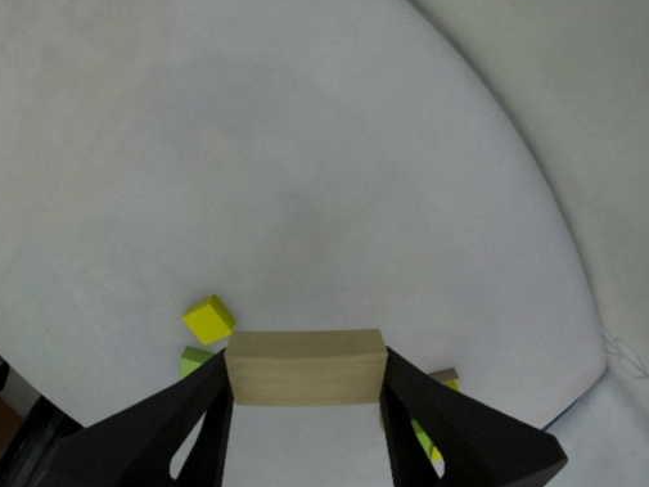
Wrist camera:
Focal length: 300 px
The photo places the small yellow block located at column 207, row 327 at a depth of 0.197 metres.
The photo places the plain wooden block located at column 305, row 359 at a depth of 0.096 metres.
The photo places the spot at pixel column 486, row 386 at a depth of 0.261 metres.
